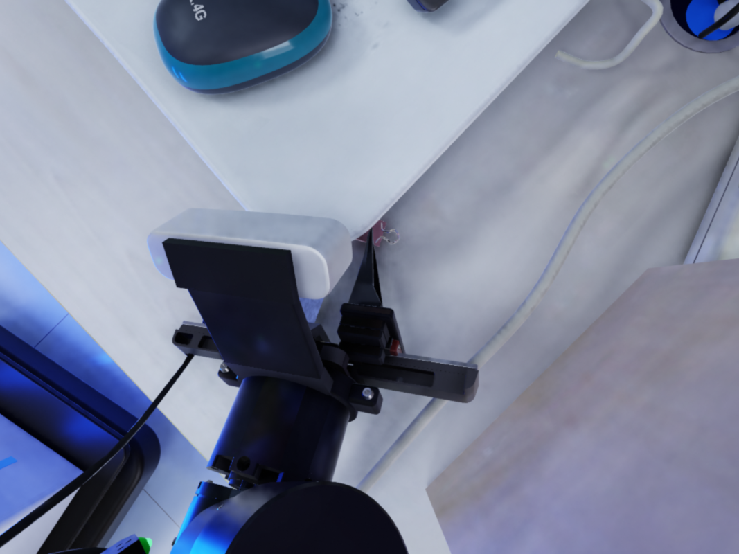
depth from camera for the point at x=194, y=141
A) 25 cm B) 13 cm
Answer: A)
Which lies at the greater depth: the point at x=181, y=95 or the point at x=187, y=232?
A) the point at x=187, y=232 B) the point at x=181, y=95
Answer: B)
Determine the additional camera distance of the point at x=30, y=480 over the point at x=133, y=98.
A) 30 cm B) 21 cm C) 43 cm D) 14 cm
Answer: C)
